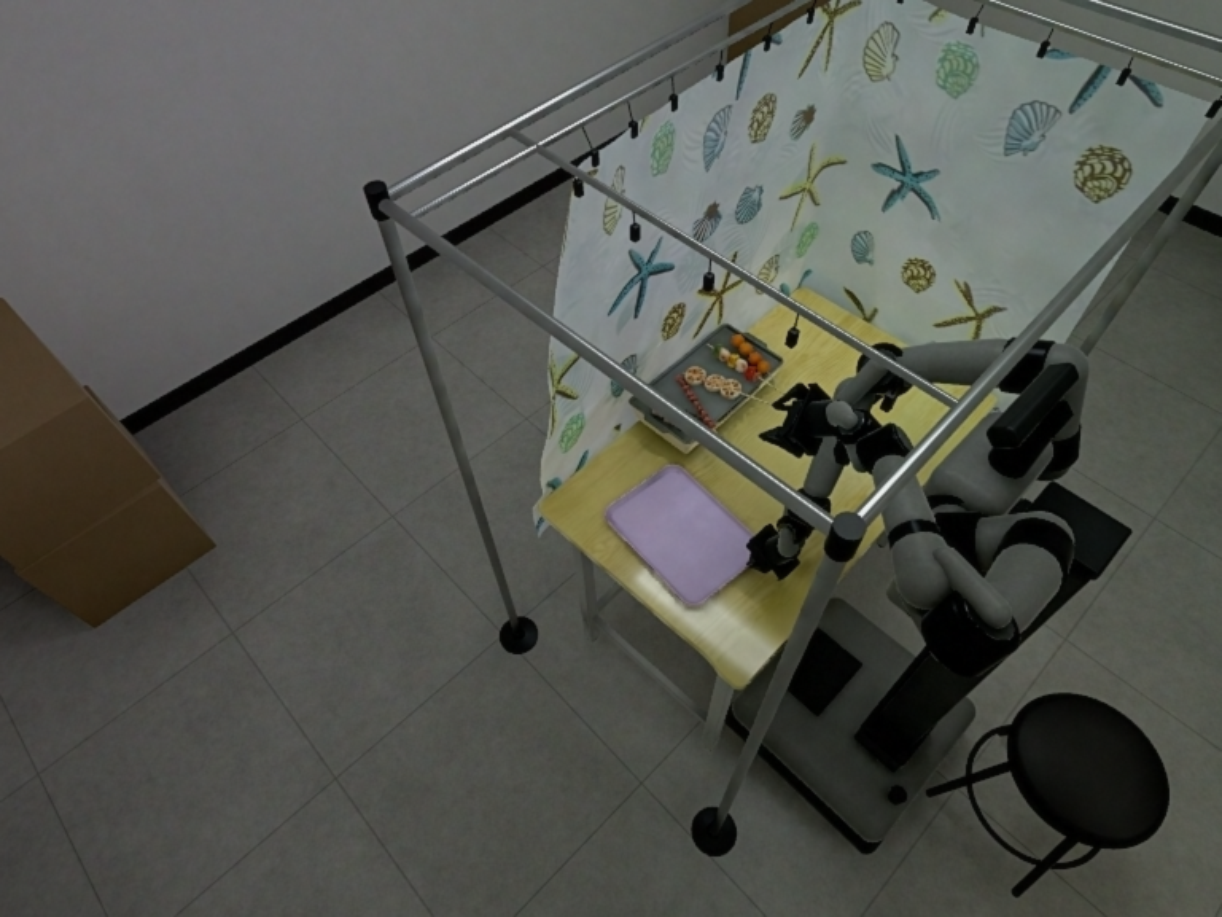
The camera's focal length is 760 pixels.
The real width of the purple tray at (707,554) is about 0.31 metres.
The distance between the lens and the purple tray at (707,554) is 1.65 metres.
